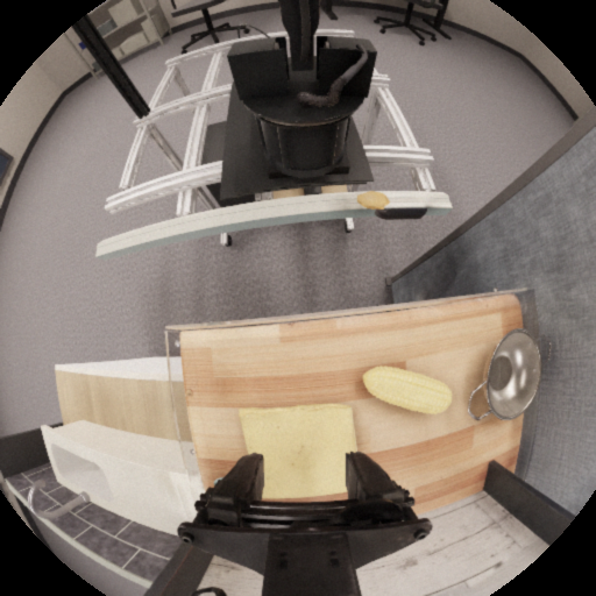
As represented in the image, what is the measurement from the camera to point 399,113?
11.07 inches

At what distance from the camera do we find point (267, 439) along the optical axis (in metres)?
0.202

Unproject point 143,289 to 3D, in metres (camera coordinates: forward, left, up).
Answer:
(0.877, 0.643, 0.036)

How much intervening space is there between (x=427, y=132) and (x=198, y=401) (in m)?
1.422

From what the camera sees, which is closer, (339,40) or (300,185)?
(339,40)

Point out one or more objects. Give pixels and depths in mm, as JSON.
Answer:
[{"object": "silver metal bowl", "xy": [501, 387], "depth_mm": 198}, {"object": "yellow corn cob", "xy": [419, 397], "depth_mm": 176}]

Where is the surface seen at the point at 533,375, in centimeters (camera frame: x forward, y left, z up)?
(17.7, -27.2, -8.9)

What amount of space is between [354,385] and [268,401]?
82 mm

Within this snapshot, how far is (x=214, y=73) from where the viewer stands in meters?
0.325

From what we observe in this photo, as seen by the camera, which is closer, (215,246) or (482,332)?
(482,332)

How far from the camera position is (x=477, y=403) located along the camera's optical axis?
0.656 feet

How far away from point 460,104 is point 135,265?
2085 millimetres

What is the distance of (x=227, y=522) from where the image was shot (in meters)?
0.070

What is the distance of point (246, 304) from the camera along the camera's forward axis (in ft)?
2.766

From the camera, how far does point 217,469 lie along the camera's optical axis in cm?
20.5

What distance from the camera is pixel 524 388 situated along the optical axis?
0.182m

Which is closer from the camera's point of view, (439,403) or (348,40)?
(348,40)

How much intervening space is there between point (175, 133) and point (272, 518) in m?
1.527
